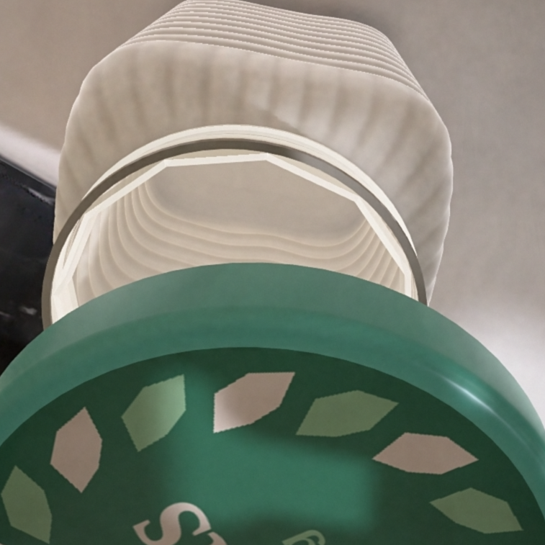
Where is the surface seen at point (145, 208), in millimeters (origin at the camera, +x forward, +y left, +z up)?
(329, 58, 29)

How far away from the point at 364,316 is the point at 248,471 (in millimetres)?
24

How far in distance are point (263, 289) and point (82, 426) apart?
1.06 inches

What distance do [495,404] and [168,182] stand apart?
0.289m

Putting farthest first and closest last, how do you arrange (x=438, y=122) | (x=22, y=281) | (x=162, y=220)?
1. (x=22, y=281)
2. (x=162, y=220)
3. (x=438, y=122)

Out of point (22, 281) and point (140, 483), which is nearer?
point (140, 483)

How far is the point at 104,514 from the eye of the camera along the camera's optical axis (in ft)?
0.303

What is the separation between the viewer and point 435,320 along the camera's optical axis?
3.53 inches

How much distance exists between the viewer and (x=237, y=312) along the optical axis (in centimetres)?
8.1

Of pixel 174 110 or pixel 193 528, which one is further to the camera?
pixel 174 110

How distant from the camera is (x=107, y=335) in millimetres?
83

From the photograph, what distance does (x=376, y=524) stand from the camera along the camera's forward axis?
0.091m

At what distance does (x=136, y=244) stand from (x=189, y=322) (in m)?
0.223

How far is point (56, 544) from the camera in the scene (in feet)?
0.311

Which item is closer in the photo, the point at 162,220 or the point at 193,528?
the point at 193,528

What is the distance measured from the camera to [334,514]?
9.1 centimetres

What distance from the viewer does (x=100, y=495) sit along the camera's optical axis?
91 mm

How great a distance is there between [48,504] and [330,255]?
0.252 meters

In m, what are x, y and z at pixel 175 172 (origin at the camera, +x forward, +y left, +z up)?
(0.355, 0.048, 0.049)

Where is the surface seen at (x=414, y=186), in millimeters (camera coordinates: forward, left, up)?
(166, -33, 20)

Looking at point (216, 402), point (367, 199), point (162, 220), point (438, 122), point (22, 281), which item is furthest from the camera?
point (22, 281)

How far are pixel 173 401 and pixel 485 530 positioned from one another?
42 millimetres

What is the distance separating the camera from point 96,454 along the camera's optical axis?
3.49 inches
